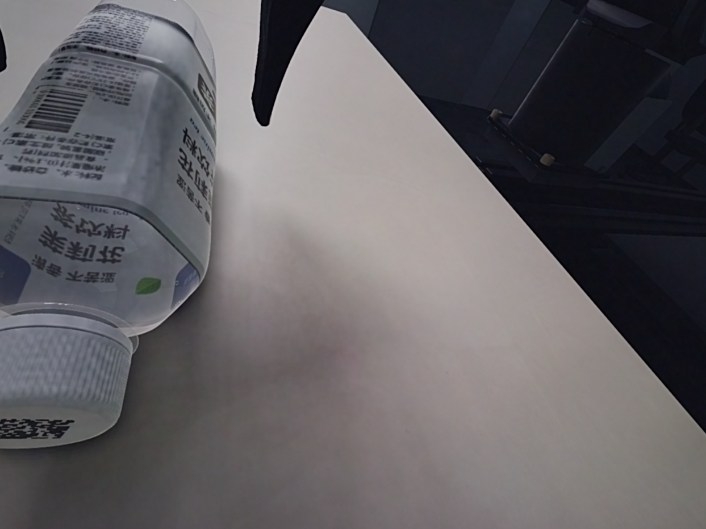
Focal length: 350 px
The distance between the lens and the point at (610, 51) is 22.9 centimetres.
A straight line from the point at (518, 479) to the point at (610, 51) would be 26.5 centimetres long.
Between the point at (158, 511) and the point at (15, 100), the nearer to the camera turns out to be the point at (158, 511).
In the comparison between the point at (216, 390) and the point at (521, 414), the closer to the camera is the point at (216, 390).
